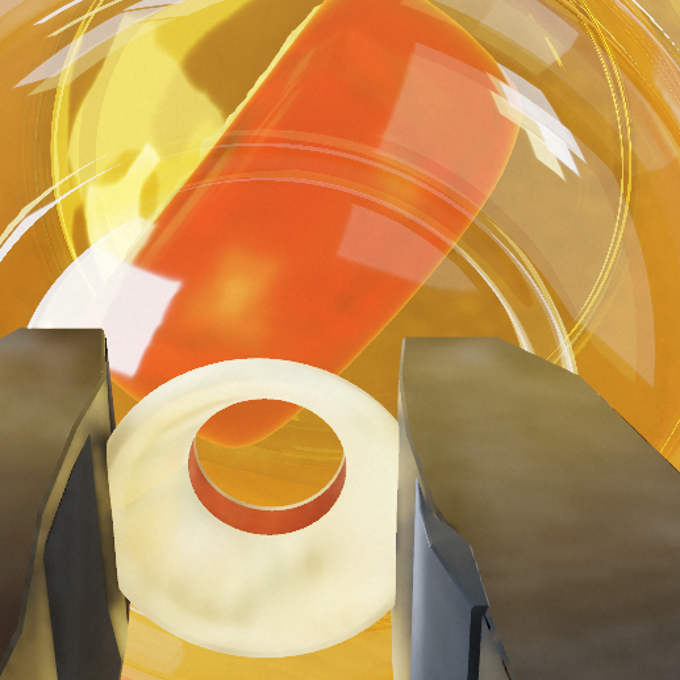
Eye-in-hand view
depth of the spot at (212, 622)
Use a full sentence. The z-distance from the camera to the spot at (212, 622) is 85 mm.
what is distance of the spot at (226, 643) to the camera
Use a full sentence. Seen from the camera, the spot at (226, 643) lies at a depth of 85 mm.
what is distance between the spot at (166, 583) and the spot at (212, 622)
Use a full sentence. Measured in 3D, the distance from the spot at (166, 583) to the spot at (212, 622) is 4 mm.
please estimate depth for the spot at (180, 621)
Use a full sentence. The range from the camera to the spot at (180, 621) is 84 mm.
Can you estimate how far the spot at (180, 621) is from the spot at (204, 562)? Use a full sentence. Measured point to point, the spot at (204, 562) and the spot at (180, 621) are 5 mm apart.
